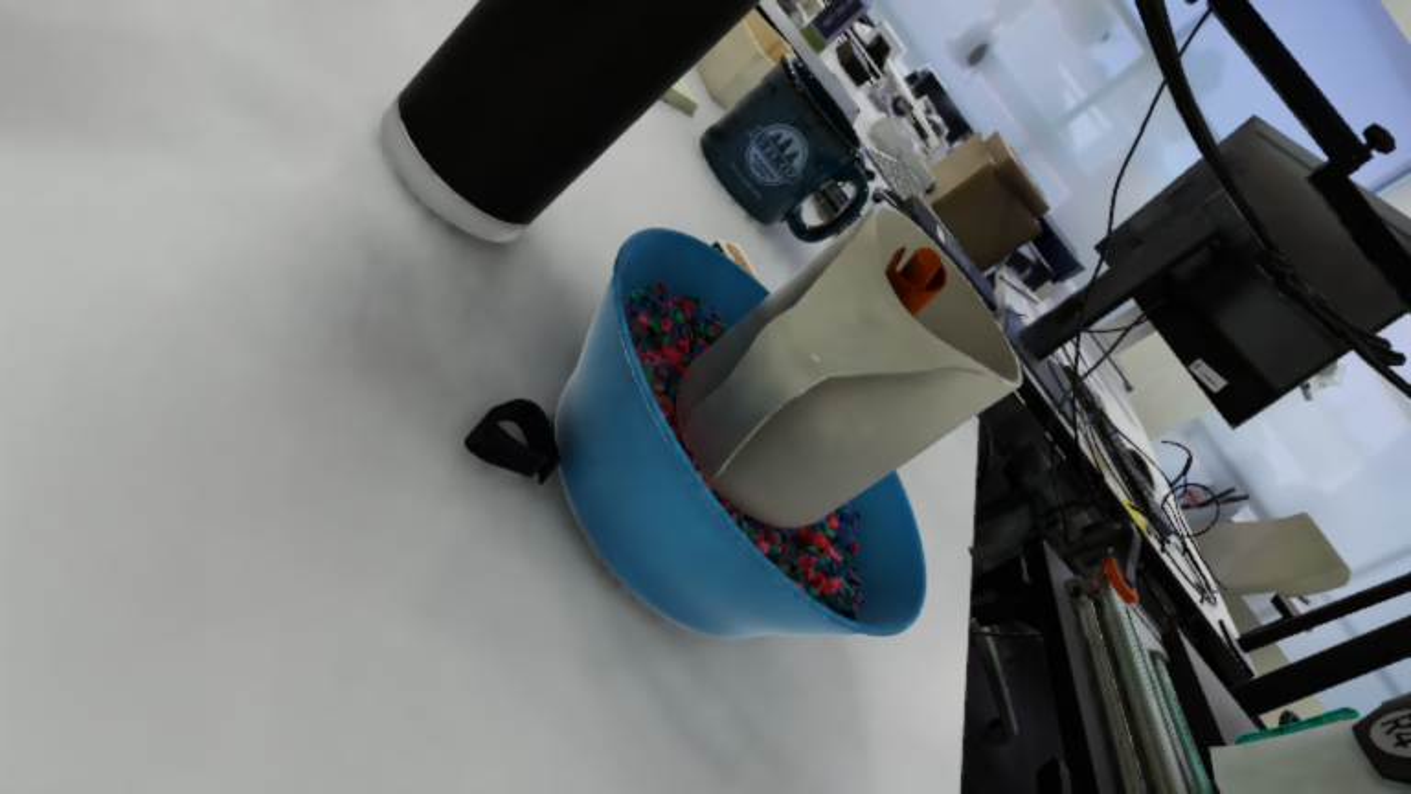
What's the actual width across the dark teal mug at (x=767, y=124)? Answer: 130 millimetres
